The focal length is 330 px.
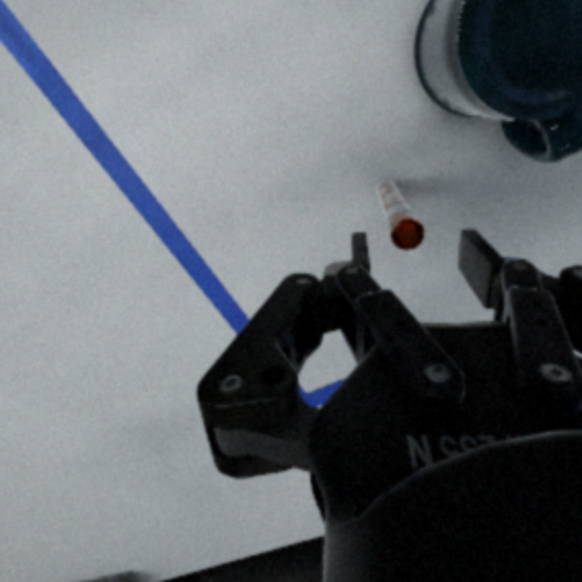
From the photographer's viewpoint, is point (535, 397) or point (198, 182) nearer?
point (535, 397)

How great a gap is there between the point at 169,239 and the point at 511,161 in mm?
317

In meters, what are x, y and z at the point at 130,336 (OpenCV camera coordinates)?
(-0.168, 0.036, 0.416)

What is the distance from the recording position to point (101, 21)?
0.779ft

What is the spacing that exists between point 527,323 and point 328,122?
0.225 m

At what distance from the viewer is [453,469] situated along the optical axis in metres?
0.046

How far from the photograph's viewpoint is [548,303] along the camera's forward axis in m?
0.089

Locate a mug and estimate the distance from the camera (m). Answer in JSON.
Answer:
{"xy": [476, 35], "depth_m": 0.132}

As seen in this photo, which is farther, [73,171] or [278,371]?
[73,171]

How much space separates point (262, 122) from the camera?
0.847 feet

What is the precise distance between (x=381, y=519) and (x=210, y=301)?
335 mm

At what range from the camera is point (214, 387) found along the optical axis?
0.291ft

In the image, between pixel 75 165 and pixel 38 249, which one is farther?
pixel 38 249

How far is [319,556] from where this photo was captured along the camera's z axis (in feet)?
3.683

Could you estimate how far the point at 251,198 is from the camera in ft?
0.979

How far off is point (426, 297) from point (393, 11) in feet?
0.823

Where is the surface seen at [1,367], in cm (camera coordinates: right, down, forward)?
(-33.0, 7.1, 47.5)

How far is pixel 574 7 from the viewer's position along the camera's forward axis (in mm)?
118
